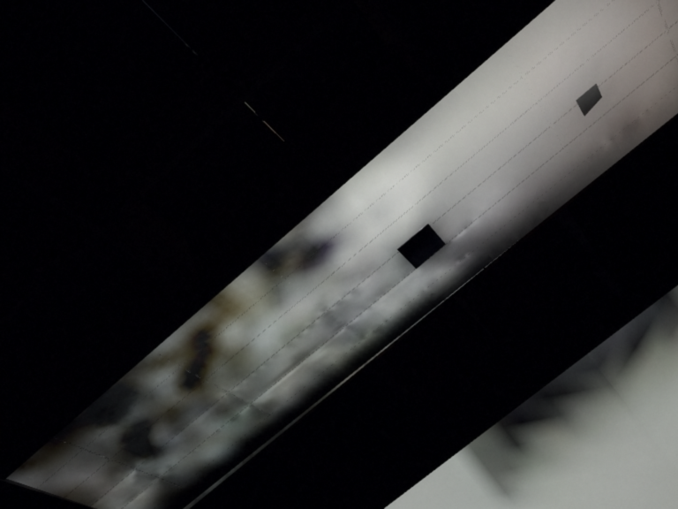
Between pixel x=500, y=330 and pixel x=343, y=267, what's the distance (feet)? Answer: 2.7 ft
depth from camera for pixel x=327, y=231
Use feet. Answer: 6.2 ft
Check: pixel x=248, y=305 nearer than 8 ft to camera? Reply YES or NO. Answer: YES
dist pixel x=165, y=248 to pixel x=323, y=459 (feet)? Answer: 4.3 ft
